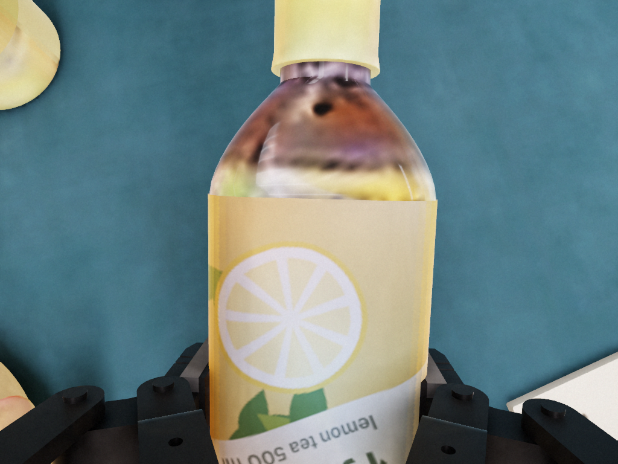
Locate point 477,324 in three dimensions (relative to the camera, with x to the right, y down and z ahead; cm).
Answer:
(7.8, 4.3, 20.5)

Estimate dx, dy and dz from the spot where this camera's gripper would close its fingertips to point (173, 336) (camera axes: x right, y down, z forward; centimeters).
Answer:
(-6.3, 0.4, 5.4)

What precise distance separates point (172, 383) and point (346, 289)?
0.154 feet

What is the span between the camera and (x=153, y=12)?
0.222 meters

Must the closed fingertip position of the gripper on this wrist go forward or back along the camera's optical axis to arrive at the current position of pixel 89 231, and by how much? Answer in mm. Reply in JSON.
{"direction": "forward", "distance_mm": 60}

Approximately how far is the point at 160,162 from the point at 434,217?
148 millimetres

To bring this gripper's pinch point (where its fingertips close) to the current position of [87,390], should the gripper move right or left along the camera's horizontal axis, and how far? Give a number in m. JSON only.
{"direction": "left", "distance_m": 0.052}

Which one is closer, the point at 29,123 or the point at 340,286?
the point at 340,286

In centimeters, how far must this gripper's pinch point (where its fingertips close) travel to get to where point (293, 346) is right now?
4.4

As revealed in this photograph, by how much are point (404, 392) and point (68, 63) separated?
21.6 centimetres

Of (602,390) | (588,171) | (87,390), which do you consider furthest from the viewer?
(588,171)

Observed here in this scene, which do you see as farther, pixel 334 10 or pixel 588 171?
pixel 588 171

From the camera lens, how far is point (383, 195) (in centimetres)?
10.3

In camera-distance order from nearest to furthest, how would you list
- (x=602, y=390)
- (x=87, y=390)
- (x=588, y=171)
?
1. (x=87, y=390)
2. (x=602, y=390)
3. (x=588, y=171)

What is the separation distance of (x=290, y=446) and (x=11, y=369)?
15.7 cm

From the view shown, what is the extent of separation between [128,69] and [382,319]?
0.184 m

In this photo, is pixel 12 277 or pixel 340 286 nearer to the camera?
pixel 340 286

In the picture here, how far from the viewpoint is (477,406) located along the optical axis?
10.0 cm

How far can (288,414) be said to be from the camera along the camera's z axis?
0.110m

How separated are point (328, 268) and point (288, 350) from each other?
0.022 meters

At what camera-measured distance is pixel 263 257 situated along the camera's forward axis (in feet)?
0.345

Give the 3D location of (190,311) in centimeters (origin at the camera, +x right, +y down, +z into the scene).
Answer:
(-5.4, 3.6, 20.4)

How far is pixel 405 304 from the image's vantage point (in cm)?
10.7

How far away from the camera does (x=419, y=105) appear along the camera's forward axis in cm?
21.8

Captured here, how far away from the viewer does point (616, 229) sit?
0.212 metres

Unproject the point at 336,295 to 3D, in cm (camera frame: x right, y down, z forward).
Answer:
(0.7, 1.5, 10.6)

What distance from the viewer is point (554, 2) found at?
0.741ft
